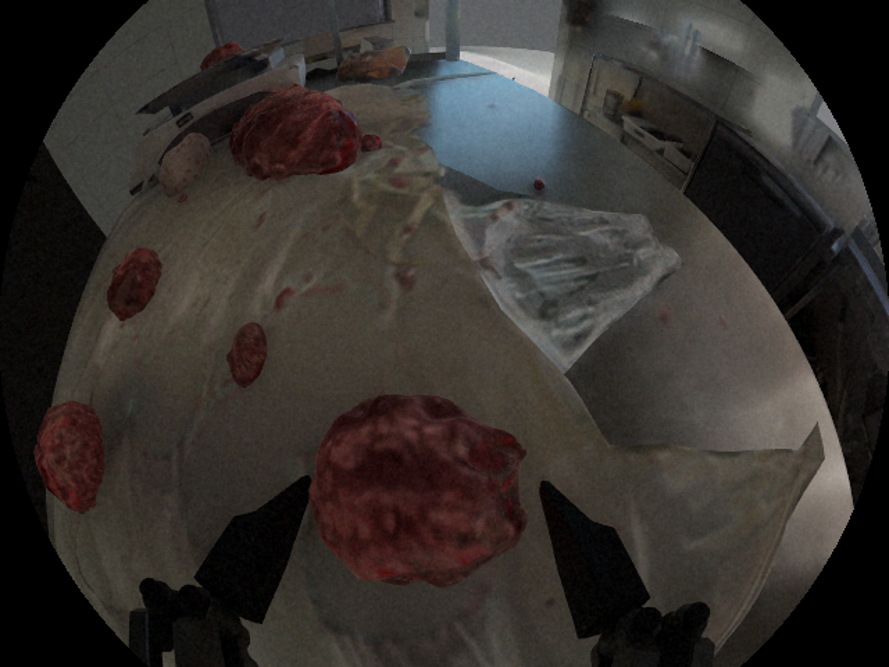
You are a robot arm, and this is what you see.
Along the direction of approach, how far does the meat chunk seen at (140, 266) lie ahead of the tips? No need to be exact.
3 inches

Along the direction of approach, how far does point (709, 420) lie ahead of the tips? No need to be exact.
1 inch

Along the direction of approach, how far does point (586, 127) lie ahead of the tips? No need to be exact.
12 inches

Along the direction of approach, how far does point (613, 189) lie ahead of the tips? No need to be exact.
7 inches

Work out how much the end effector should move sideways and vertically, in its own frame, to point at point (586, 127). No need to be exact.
right 8 inches; up 11 inches

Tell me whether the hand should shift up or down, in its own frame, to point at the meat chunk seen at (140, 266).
up

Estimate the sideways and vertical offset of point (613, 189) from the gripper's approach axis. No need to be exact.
right 7 inches; up 6 inches

